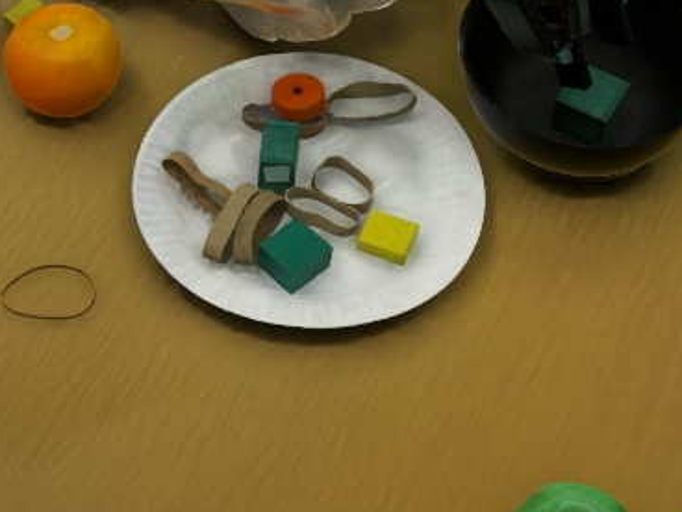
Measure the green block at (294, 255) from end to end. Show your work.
True size ~ 3.9 cm
Endpoints: (272, 278), (316, 233)
Size in the image = sqrt((316 - 272)**2 + (278 - 233)**2) = 63 px
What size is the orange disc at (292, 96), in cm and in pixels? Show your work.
True size ~ 3.6 cm
Endpoints: (270, 96), (325, 96)
Size in the image = 325 - 270 = 55 px
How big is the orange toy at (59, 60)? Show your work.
True size ~ 7.6 cm
Endpoints: (3, 60), (121, 60)
Size in the image = 121 - 3 = 118 px
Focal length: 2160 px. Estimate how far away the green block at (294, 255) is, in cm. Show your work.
Distance = focal length * true size / size in the image = 2160 * 3.9 / 63 = 133.7 cm
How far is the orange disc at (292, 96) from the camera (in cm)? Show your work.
Distance = focal length * true size / size in the image = 2160 * 3.6 / 55 = 141.4 cm
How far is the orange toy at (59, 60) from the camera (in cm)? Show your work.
Distance = focal length * true size / size in the image = 2160 * 7.6 / 118 = 139.1 cm
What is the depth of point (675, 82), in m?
1.460
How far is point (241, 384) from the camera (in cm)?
130.6
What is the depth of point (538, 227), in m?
1.400
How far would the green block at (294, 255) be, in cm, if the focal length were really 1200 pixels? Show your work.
Distance = focal length * true size / size in the image = 1200 * 3.9 / 63 = 74.3 cm
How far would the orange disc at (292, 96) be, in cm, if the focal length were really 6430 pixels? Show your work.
Distance = focal length * true size / size in the image = 6430 * 3.6 / 55 = 420.9 cm
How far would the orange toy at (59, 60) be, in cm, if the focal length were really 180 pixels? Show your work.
Distance = focal length * true size / size in the image = 180 * 7.6 / 118 = 11.6 cm
